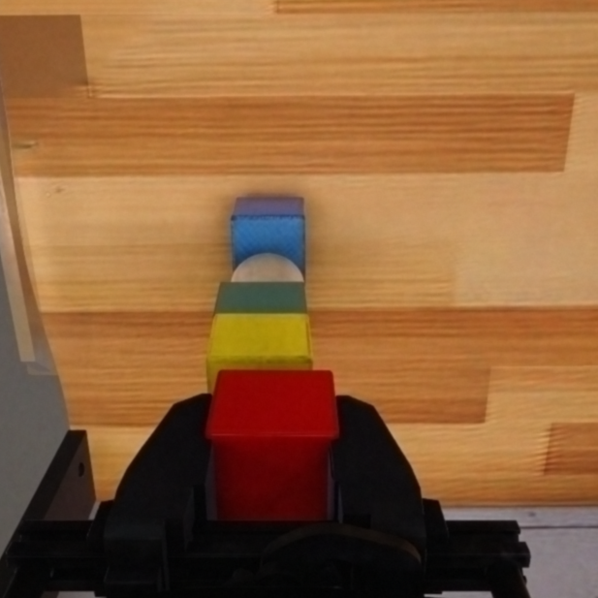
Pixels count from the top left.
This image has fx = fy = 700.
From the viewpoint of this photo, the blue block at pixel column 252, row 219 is 265 mm away.
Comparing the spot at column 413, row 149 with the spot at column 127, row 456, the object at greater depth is the spot at column 127, row 456.
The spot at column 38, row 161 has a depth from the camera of 285 mm.
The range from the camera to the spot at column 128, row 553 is 130 mm.
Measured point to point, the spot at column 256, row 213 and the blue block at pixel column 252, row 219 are 4 mm apart.
